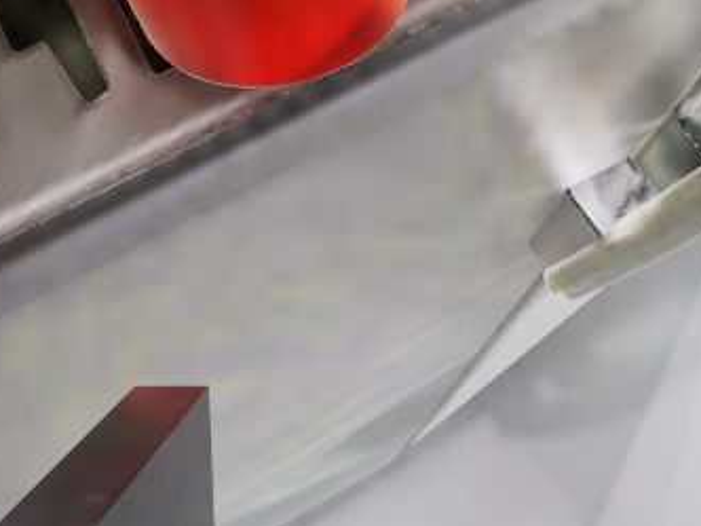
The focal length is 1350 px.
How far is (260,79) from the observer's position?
0.785 feet

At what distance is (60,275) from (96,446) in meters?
0.164

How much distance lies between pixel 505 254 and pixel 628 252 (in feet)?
0.276

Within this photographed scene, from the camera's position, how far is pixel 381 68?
26.7 cm

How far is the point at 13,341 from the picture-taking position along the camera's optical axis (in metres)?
0.302

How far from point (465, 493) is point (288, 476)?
43.2 centimetres

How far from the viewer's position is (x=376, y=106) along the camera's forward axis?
0.903ft

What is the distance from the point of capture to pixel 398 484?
1.233m

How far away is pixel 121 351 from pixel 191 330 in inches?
1.05

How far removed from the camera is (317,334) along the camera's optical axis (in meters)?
0.489

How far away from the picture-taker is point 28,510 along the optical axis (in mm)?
87

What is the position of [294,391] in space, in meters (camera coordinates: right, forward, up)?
(-0.023, 0.572, -0.054)

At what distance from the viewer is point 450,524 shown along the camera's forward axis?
4.027 ft

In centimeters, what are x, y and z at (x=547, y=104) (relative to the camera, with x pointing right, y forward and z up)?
(5.5, 37.4, 4.4)

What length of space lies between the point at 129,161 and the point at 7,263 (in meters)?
0.029

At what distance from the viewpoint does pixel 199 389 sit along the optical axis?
0.115m

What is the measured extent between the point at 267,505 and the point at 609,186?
1.617ft

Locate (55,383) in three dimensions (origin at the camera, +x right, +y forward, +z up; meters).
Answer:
(-0.075, 0.352, -0.031)
